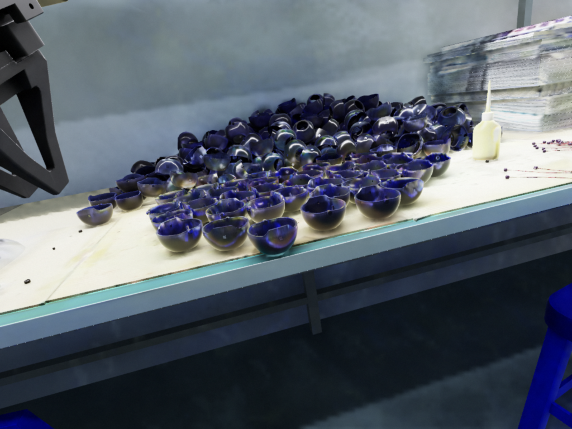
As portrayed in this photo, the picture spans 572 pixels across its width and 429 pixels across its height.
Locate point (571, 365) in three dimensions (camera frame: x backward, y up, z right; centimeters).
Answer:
(-102.2, -47.7, 90.2)

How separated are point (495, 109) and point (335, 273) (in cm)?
80.6

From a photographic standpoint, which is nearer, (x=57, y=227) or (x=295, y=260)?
(x=295, y=260)

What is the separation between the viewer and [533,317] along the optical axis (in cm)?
123.6

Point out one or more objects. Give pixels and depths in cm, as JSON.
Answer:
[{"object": "yellow glue bottle", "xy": [481, 146], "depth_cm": 68.2}, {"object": "dark blue shell", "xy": [387, 198], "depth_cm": 50.7}, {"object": "dark blue housing", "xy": [232, 232], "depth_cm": 43.5}]

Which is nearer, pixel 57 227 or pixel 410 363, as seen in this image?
pixel 57 227

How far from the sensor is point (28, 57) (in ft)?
0.564

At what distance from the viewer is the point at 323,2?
1041mm

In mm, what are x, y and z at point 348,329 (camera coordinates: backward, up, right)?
(-1323, -472, 255)

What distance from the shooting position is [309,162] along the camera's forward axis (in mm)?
830

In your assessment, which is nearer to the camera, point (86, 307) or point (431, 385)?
point (86, 307)

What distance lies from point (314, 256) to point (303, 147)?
0.468m

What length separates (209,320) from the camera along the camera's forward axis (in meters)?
1.221

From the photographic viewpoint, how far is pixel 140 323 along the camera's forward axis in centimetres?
122.6

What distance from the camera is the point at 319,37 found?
1.069m

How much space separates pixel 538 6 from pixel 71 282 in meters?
1.694

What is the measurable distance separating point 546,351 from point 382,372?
537mm

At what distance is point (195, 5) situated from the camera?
965 millimetres
